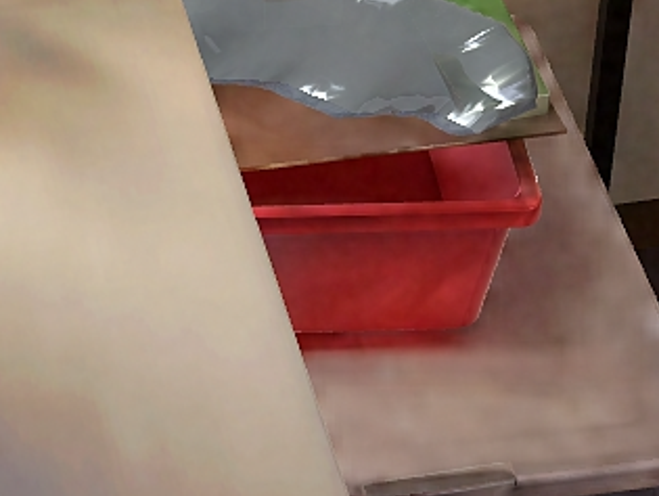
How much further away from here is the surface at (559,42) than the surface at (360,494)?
Measured from the camera, the surface at (559,42) sits behind the surface at (360,494) by 0.55 m.
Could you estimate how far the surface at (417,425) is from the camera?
Relative to the camera, the surface at (417,425) sits at a depth of 1.99 m.
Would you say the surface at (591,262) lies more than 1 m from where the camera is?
yes
